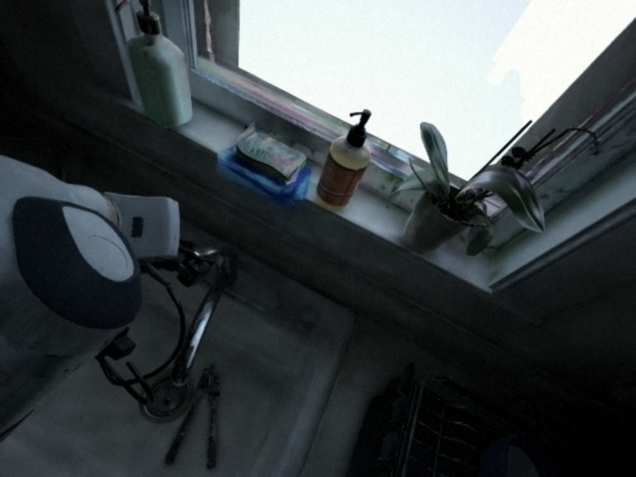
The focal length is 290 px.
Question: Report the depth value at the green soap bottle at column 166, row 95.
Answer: I'd say 0.485 m.

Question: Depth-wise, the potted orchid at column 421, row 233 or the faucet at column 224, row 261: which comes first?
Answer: Going with the potted orchid.

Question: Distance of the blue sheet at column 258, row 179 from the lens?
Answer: The camera is 0.520 m from the blue sheet at column 258, row 179.

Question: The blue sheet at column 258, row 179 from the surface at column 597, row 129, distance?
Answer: Estimated: 0.491 m.

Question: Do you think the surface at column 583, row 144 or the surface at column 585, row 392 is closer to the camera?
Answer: Looks like the surface at column 583, row 144.

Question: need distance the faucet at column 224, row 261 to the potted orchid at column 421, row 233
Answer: Around 0.369 m, point to point.

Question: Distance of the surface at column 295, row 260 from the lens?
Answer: 0.706 m or so.

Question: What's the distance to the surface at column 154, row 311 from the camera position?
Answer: It's roughly 0.769 m from the lens.

